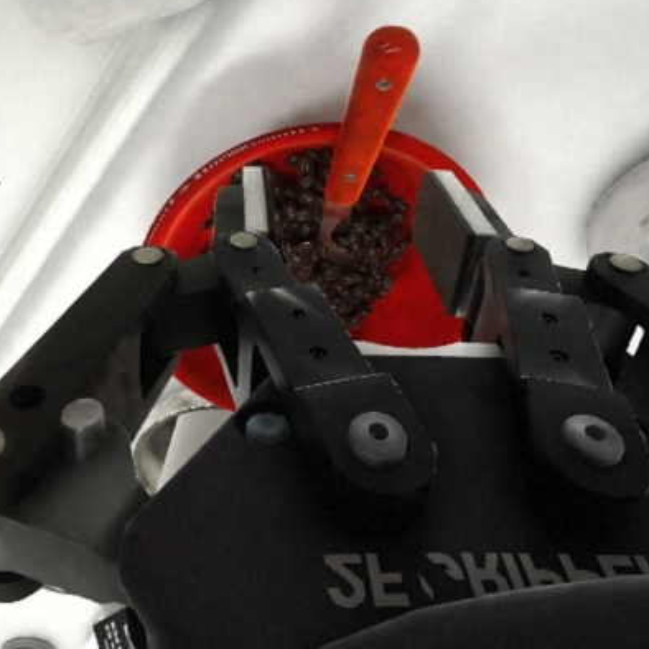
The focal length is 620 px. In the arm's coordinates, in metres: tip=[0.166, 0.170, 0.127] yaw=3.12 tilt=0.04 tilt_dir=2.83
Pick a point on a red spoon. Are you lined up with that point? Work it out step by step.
Red spoon: pixel (381, 96)
Where the gripper would land: (285, 64)
Offset right in the image ≈ 0.021 m
Offset up in the image ≈ 0.014 m (measured in the arm's xy plane; from this camera angle, the point appears below the landing spot)
Image right, in the arm's axes = (cos(yaw), sin(yaw)) = (cos(3.12), sin(3.12)) = (-1.000, 0.022)
Image up, in the arm's axes = (-sin(yaw), cos(yaw)) = (-0.022, -1.000)
Move = offset right × image right + offset up × image up = 0.021 × (-1.000, 0.022) + 0.014 × (-0.022, -1.000) = (-0.021, -0.014) m
Target = tip + move = (0.166, 0.170) + (-0.021, -0.014) = (0.145, 0.156) m
Distance to move = √((-0.021)² + (-0.014)²) = 0.025 m
Lined up (within 0.02 m)? 0.025 ≥ 0.02, so no
